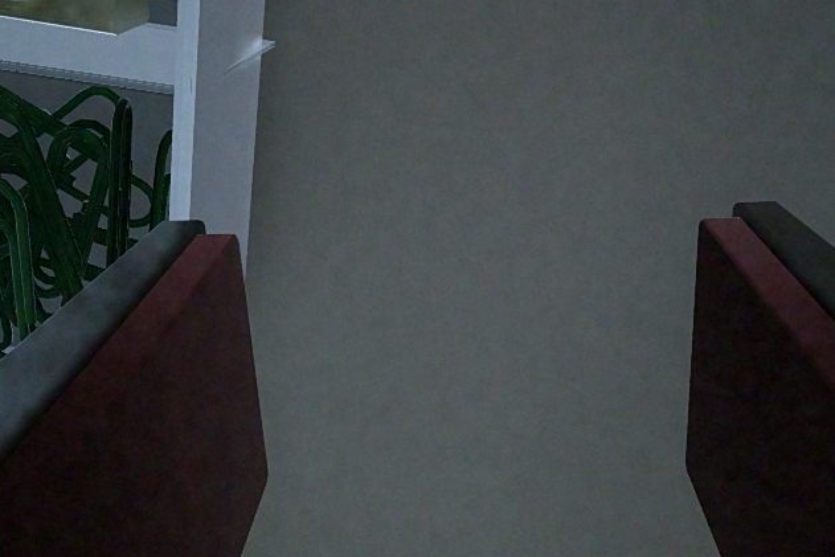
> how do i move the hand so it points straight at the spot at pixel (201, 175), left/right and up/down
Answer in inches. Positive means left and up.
1.0, 0.4
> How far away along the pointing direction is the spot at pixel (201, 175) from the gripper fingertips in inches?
0.7
